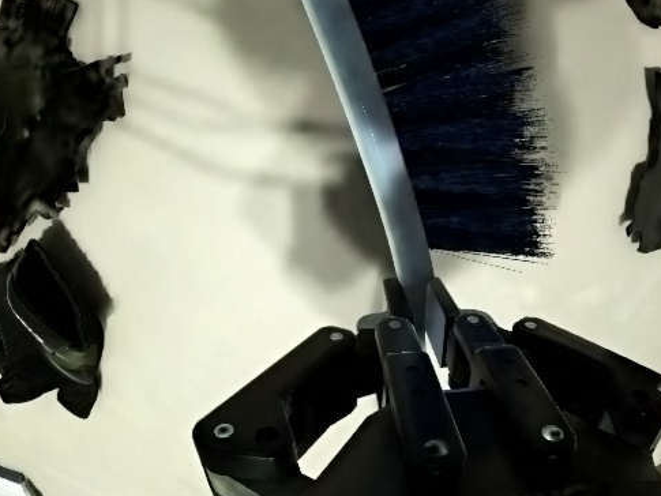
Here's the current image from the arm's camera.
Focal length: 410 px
**left or right of the jaws: the black glove at [14, 112]**
left

**Going 4cm along the direction the fingers point: short of the black glove at [14, 112] still?**
yes

**In the camera's picture, would you move the gripper up or down to point at the black glove at [14, 112]?**
up

